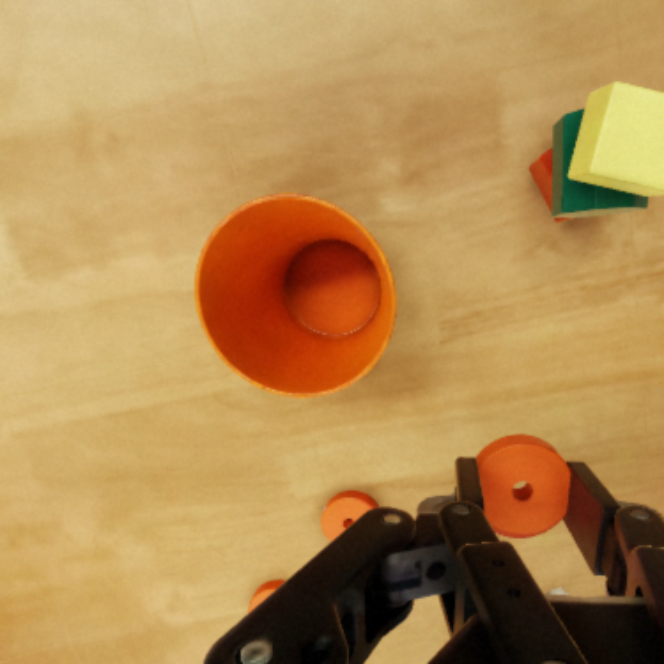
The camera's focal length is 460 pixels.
[request] distance from camera to the orange cup at (296, 323)? No need to be exact. Answer in a sentence.
[reply] The distance from the camera to the orange cup at (296, 323) is 27 cm.
[request] Depth to the orange disc at (533, 507), please. No need to be exact. Answer in a sentence.
[reply] Seen from the camera, the orange disc at (533, 507) lies at a depth of 14 cm.
[request] Let me know the depth of the yellow cube at (634, 124). No need to be exact. Answer in a sentence.
[reply] The z-distance from the camera to the yellow cube at (634, 124) is 15 cm.
[request] What depth would a depth sensor at the camera report for the surface at (23, 661)? No need to be exact. Answer in a sentence.
[reply] The distance from the camera to the surface at (23, 661) comes out to 35 cm.
[request] Measure how far the yellow cube at (634, 124) and the orange cup at (296, 323) are from each other. No need to be exact. Answer in a sentence.
[reply] From the yellow cube at (634, 124) to the orange cup at (296, 323) it is 18 cm.
[request] I'd like to know the distance between the surface at (339, 293) and the orange disc at (533, 507). No need to be exact. Answer in a sentence.
[reply] Between the surface at (339, 293) and the orange disc at (533, 507), the distance is 16 cm.
